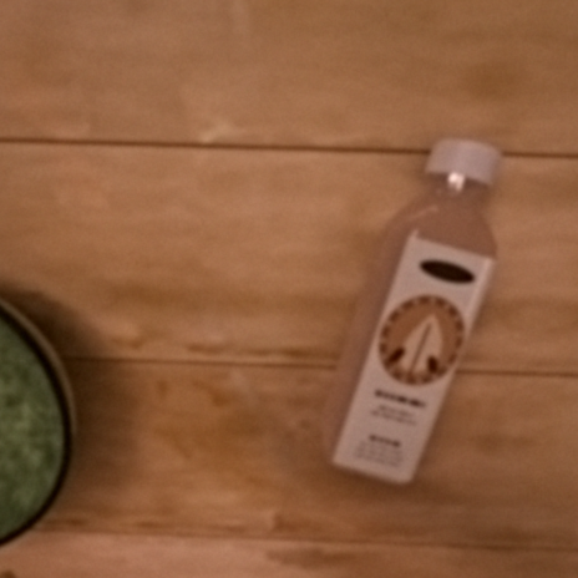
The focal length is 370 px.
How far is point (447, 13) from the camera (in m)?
0.222
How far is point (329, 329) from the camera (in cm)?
26.3
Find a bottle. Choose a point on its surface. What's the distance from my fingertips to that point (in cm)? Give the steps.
Where the fingertips would meet: at (297, 523), depth ~ 11.8 cm
Bottle: at (445, 251), depth ~ 19.5 cm
Forward = object depth - fingertip depth = 19.5 - 11.8 = 7.7 cm
Right of the fingertips ~ 8.3 cm
Down from the fingertips ~ -9.7 cm
Total distance = sqrt(forward**2 + right**2 + down**2) = sqrt(7.7**2 + 8.3**2 + (-9.7)**2) = 14.9 cm
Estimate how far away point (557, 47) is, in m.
0.225
